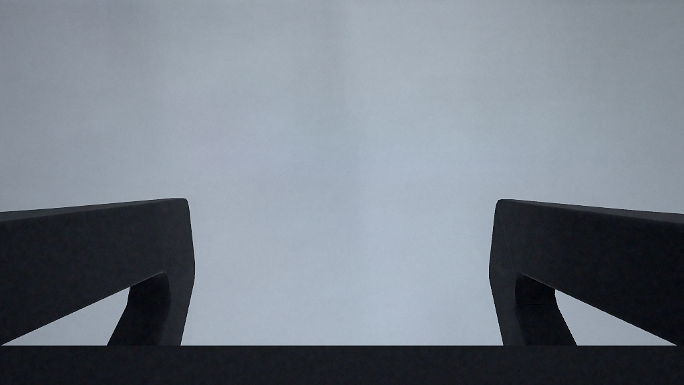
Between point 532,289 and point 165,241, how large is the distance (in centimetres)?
5.2

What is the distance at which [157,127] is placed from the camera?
182 mm

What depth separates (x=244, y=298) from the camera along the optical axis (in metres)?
0.205

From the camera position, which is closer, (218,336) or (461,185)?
(461,185)

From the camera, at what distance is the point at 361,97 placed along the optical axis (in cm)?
18.0

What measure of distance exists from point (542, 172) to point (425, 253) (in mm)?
45

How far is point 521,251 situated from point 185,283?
0.051m

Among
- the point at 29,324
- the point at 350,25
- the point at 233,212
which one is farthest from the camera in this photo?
the point at 233,212

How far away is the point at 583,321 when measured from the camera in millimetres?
210

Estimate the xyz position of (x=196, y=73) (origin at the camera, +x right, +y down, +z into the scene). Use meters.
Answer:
(-0.042, -0.034, 0.176)

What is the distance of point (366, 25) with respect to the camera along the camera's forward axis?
0.172m

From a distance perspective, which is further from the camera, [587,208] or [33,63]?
[33,63]

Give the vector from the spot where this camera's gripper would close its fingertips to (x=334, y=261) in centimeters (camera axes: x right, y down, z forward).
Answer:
(-0.2, 1.5, 9.9)

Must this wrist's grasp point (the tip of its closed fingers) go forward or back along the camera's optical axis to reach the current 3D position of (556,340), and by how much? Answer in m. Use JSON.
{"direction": "back", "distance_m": 0.018}

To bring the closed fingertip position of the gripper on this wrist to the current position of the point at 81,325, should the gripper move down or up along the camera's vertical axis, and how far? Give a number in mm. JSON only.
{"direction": "down", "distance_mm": 38}

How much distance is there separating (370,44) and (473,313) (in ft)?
0.320

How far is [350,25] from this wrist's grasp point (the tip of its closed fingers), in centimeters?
8.9

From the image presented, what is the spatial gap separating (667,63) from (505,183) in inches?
2.23

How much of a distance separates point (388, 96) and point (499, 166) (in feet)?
0.136

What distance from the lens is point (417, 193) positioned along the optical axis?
191mm

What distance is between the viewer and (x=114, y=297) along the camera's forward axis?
20.5cm

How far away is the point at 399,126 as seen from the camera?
183 mm

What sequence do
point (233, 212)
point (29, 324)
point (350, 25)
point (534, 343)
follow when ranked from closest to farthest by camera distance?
point (29, 324), point (534, 343), point (350, 25), point (233, 212)

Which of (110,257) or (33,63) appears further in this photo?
(33,63)

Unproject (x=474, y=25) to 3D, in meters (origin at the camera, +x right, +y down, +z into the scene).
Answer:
(0.037, -0.047, 0.172)

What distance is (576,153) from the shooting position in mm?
187

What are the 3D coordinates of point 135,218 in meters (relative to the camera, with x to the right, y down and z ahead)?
(-0.025, 0.003, 0.074)
